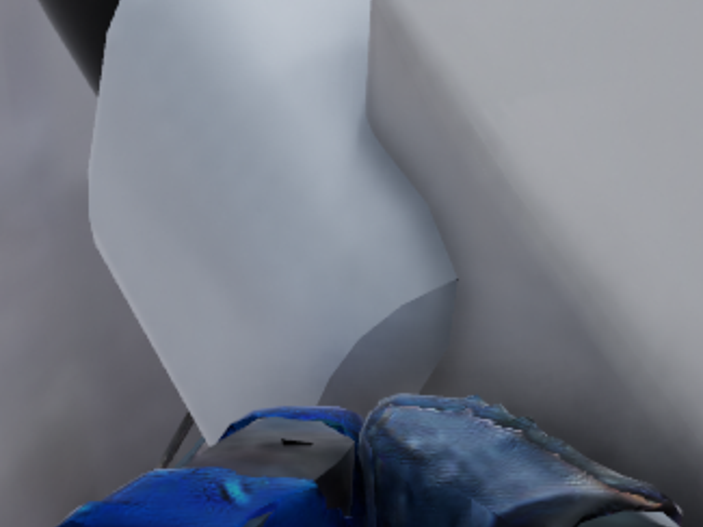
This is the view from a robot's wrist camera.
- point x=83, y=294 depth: 139 centimetres
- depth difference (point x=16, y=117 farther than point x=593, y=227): 113 centimetres
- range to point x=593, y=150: 7 centimetres
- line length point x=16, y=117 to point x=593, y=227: 121 centimetres
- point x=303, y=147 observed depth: 8 centimetres
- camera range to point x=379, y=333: 8 centimetres
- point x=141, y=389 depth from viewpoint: 158 centimetres
